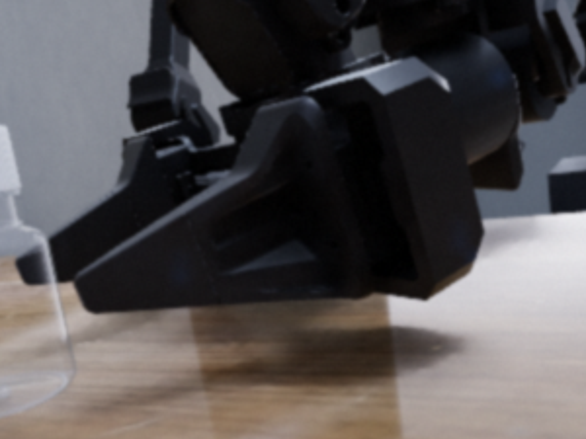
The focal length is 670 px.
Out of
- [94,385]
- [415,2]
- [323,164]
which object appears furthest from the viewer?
[415,2]

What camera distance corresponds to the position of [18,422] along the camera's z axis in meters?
0.18

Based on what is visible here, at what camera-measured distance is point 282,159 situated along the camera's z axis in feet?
0.62

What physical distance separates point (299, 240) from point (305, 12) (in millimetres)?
74

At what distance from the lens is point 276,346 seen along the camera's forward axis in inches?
8.45

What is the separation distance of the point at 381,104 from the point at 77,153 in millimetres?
1269

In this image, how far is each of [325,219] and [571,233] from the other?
7.16 inches

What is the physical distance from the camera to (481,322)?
0.680 ft

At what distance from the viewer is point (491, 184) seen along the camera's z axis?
31.9 cm

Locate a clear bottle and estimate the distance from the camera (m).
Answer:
(14,324), 0.184 m

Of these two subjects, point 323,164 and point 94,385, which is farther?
point 94,385

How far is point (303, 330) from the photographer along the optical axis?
0.23 meters

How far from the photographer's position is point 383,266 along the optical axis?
0.659ft

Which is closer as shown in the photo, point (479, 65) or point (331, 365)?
point (331, 365)

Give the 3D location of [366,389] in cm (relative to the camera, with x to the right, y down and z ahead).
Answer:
(1.9, 4.3, 16.8)

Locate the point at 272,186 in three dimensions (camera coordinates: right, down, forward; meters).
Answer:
(-0.006, -0.009, 0.189)

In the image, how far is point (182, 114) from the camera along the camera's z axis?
0.80 m

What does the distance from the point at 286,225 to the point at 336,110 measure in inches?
2.53
